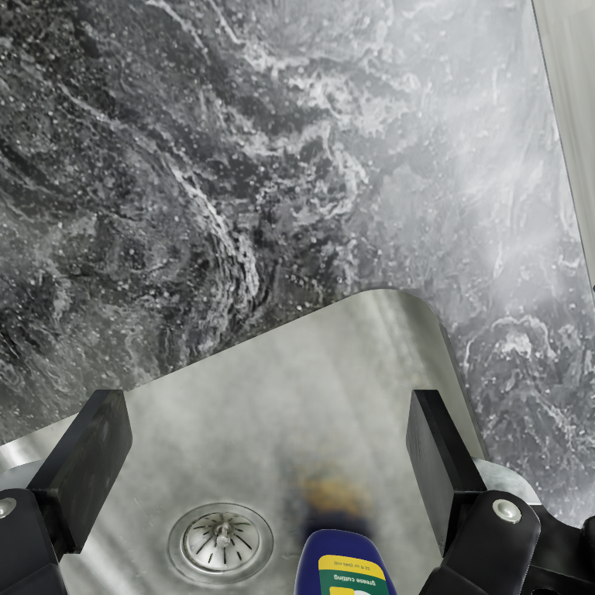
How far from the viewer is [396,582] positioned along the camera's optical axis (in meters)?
0.49

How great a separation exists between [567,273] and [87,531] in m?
0.25

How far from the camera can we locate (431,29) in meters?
0.19

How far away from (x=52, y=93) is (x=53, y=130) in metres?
0.02

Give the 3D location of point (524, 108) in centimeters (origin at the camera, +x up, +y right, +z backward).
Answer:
(9.3, 11.2, -20.7)

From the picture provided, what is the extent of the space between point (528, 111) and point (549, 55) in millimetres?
1063

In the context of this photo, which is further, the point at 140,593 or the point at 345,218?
the point at 140,593

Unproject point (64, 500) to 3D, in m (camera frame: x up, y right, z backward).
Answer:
(-0.045, -0.051, -0.092)

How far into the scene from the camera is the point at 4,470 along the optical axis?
38.8 centimetres

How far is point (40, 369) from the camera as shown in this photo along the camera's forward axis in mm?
229

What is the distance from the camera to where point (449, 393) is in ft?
1.09

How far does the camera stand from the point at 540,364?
251 mm

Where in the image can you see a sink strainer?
[205,545]

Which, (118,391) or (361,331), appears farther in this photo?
(361,331)

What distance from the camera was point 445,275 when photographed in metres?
0.23

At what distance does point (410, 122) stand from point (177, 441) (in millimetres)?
358

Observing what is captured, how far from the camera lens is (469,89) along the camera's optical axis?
0.664 ft

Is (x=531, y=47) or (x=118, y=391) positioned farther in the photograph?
(x=531, y=47)
